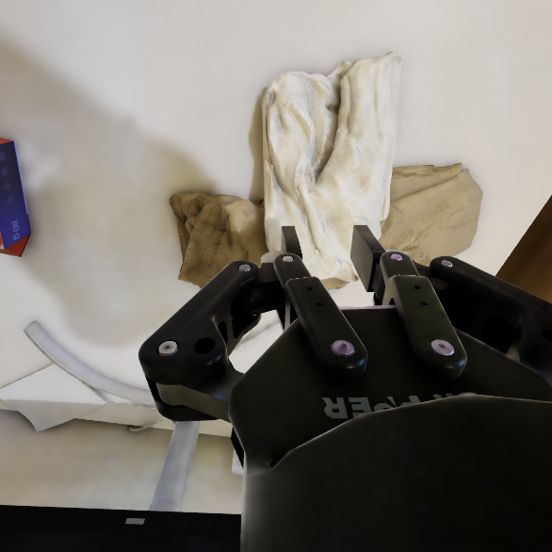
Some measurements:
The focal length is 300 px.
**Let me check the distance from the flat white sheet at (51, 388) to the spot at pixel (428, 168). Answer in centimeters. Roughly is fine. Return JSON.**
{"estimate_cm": 64}

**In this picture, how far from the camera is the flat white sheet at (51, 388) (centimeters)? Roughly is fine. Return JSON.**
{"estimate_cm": 50}

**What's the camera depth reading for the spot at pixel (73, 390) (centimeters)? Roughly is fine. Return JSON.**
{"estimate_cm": 50}

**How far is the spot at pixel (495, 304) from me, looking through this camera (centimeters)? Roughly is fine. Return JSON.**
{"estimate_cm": 11}

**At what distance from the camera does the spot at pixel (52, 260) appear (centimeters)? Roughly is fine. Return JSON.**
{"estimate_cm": 38}

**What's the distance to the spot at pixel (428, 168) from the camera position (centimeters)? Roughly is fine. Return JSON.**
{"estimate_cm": 31}

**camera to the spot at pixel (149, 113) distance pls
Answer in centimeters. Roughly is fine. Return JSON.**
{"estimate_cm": 29}

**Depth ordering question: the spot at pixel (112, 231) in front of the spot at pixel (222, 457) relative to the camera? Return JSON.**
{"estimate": true}

